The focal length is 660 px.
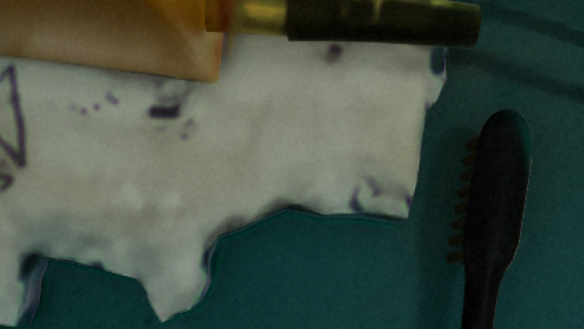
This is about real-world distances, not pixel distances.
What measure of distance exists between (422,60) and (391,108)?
1.1 cm

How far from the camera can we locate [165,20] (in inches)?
3.55

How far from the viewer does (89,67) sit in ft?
0.381

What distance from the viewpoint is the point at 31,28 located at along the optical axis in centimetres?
9.9

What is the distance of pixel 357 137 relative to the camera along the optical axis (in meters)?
0.117

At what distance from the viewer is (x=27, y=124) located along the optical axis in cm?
11.3

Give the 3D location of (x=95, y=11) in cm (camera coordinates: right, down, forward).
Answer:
(-2.6, -2.0, 8.9)

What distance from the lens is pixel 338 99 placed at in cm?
11.8

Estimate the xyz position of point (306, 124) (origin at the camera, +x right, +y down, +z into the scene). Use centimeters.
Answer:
(0.3, -0.7, 11.7)

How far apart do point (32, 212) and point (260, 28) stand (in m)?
0.048

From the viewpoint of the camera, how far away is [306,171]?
115 millimetres

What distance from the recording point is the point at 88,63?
0.113 meters

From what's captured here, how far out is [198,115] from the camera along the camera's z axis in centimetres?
11.6

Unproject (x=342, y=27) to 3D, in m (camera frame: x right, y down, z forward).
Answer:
(0.008, -0.021, 0.103)

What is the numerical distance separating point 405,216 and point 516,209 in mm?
19

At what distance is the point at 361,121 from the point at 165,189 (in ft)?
0.118

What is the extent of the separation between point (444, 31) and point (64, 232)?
0.070 metres

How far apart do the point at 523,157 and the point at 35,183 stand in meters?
0.083
